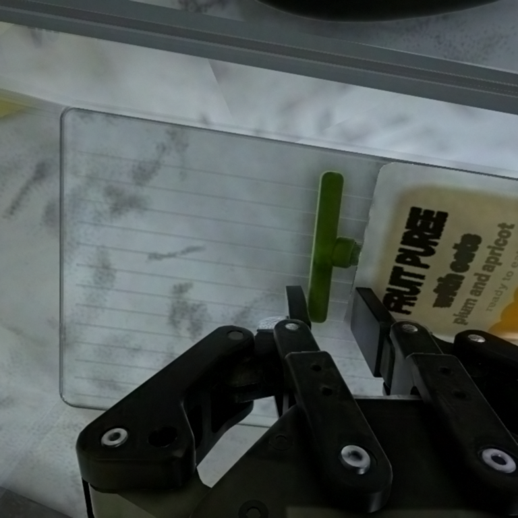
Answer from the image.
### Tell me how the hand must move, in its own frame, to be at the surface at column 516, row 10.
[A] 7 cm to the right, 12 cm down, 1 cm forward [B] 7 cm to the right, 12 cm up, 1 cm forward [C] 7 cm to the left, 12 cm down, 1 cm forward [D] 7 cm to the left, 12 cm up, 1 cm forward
[B]

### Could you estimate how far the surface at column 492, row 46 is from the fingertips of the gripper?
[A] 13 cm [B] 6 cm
[A]

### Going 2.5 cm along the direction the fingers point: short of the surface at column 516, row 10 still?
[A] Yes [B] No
[B]

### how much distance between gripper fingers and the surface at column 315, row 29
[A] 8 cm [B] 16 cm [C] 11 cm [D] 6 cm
[C]

